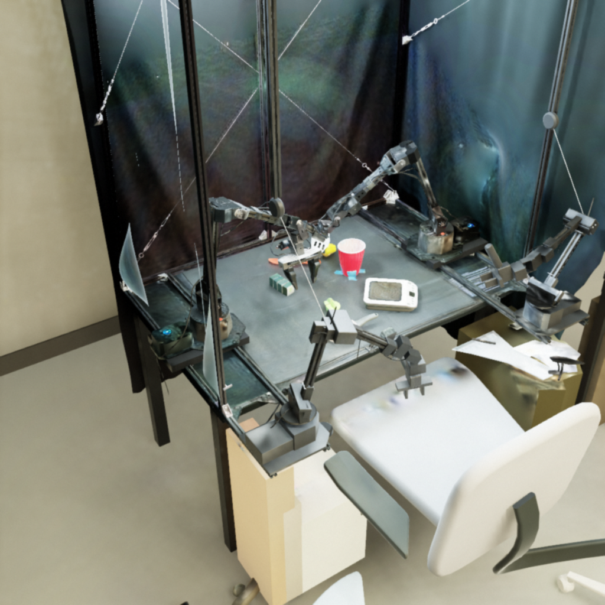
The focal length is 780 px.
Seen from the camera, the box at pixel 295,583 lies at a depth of 2.56 metres.
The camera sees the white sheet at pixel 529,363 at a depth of 2.64 metres.
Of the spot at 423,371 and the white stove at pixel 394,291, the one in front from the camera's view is the spot at 423,371.
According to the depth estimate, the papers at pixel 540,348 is 2.68 metres from the camera.
